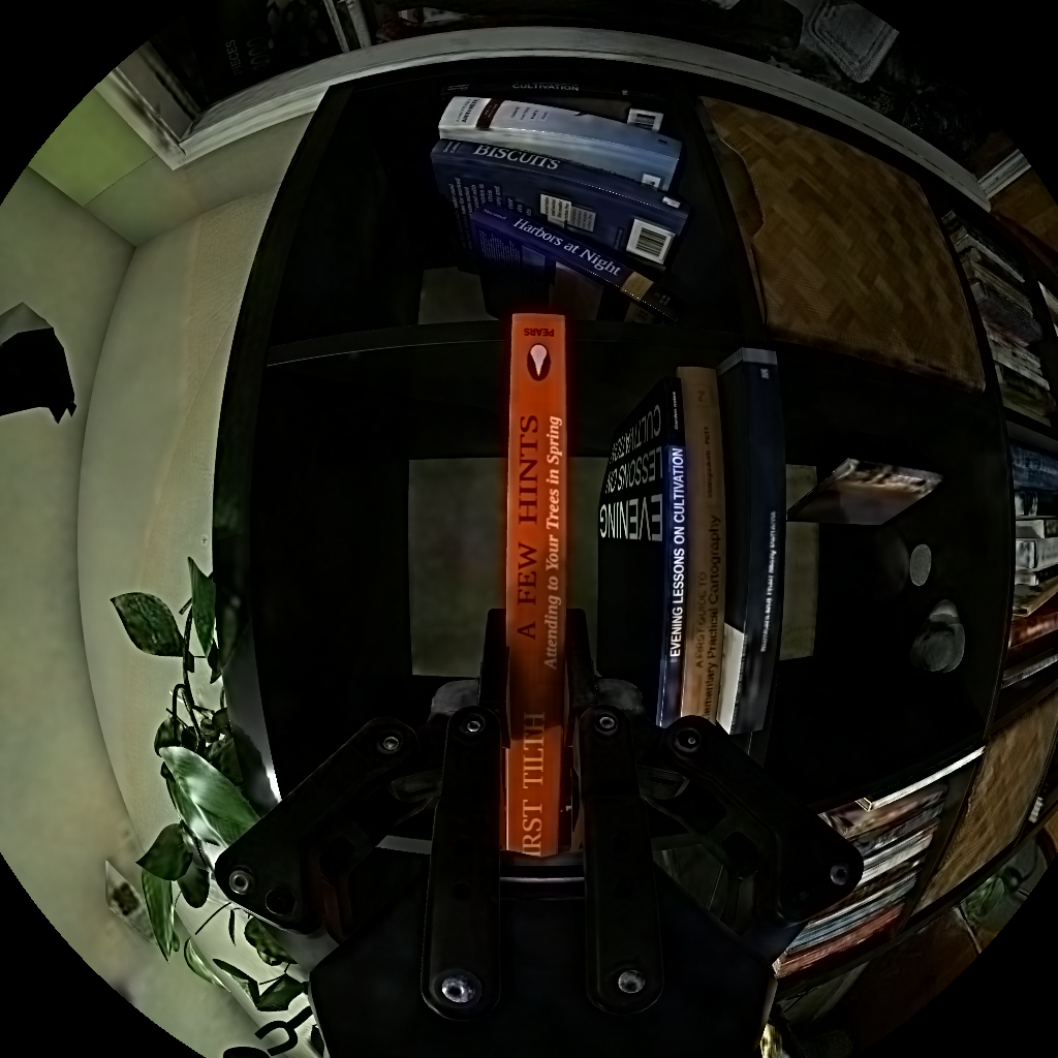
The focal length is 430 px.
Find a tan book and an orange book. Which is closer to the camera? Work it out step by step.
Tan book: pixel (704, 457), depth ≈ 24.7 cm
Orange book: pixel (546, 392), depth ≈ 11.7 cm
Depths: 11.7 < 24.7
Answer: orange book
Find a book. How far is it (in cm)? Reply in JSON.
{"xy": [646, 463], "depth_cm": 28.5}
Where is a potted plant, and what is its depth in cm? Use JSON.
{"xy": [189, 774], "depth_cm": 21.1}
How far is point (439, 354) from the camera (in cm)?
26.3
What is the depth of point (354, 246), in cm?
36.2
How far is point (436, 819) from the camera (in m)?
0.06
